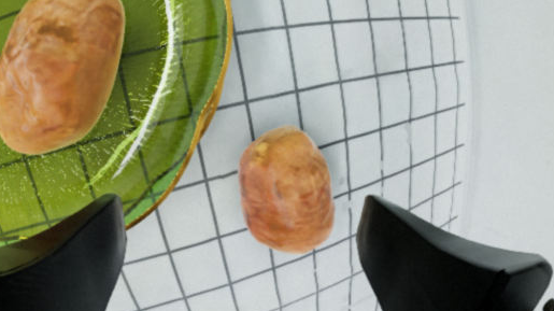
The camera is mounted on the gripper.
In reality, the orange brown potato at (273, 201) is 5.9 centimetres wide.
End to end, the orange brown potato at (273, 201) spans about 8.3 centimetres.
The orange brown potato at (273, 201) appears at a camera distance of 18.9 centimetres.
